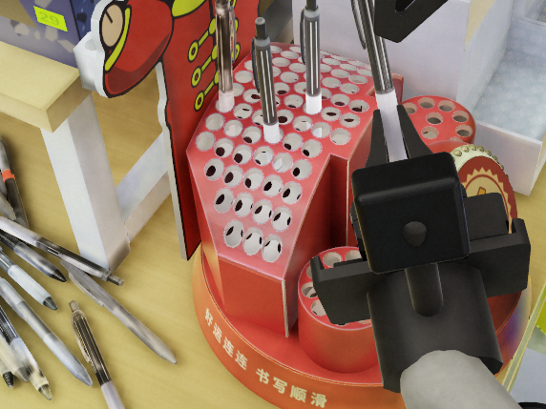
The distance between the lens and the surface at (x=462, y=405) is 39.8 cm.
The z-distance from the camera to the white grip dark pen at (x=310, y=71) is 63.5 cm.
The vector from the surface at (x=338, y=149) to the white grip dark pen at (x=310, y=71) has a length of 5.7 cm.
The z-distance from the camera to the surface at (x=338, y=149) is 64.5 cm.
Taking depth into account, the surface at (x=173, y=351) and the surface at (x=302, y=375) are 12.1 cm apart.
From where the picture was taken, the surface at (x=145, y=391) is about 72.5 cm away.
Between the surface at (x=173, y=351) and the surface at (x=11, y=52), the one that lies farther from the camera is the surface at (x=173, y=351).
